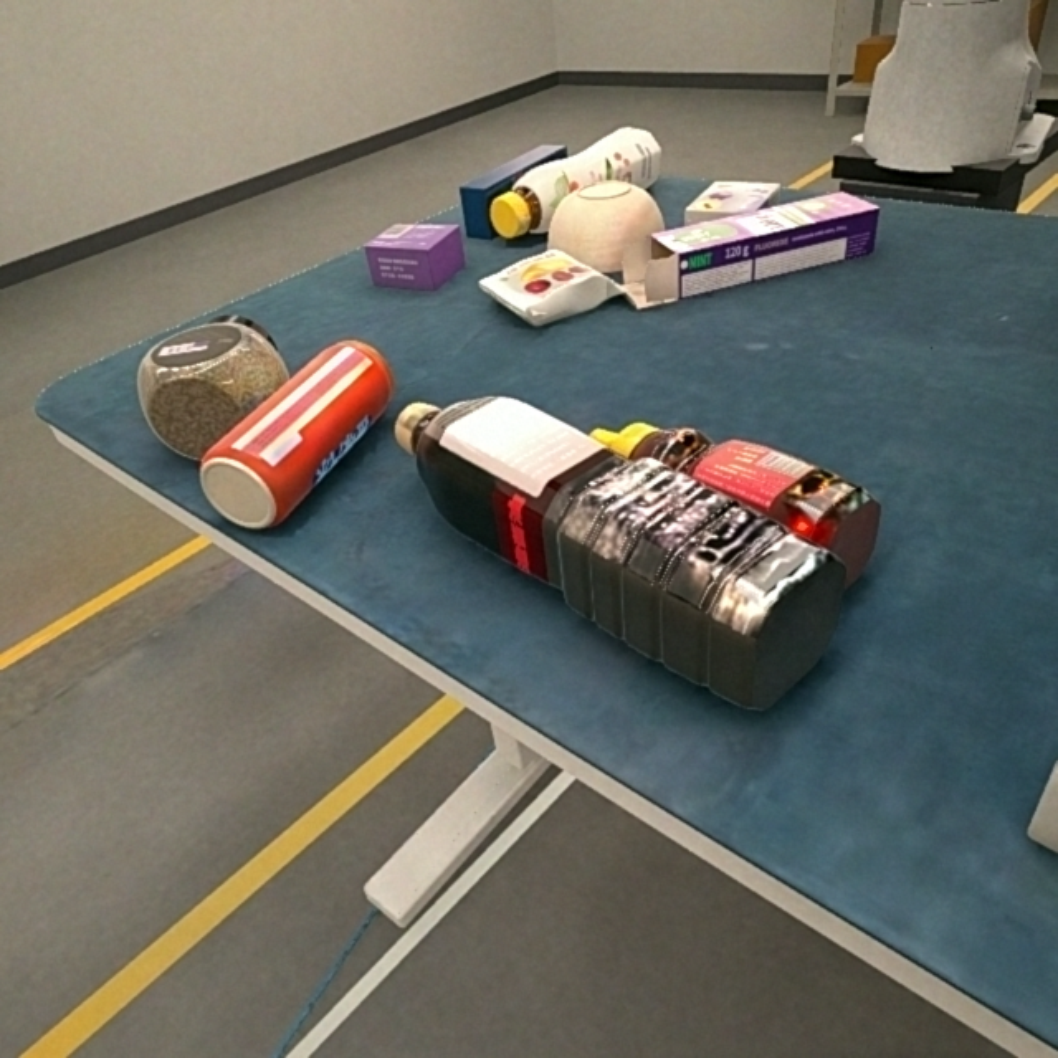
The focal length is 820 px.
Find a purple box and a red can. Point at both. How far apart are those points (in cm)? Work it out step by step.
Purple box: at (389, 255), depth ≈ 75.6 cm
Red can: at (356, 386), depth ≈ 52.7 cm
Offset across the image ≈ 16.1 cm
Depth offset = 75.6 − 52.7 = 22.9 cm
Total distance = √(offset across the image² + depth offset²) = √(16.1² + 22.9²) = 28.0 cm
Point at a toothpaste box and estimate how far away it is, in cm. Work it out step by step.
Position in the image: (662, 262)
Edge pixels: (623, 276), (877, 219)
Span in the image = √((877 − 623)² + (276 − 219)²) = 260 px
Physical span ≈ 21.6 cm
Depth = focal length × physical span / span in the image = 820 × 21.6 / 260 = 68.1 cm
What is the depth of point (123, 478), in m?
0.594
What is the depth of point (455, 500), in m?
0.424
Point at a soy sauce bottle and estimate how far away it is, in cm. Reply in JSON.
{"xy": [667, 572], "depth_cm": 32.7}
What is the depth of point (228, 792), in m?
1.215
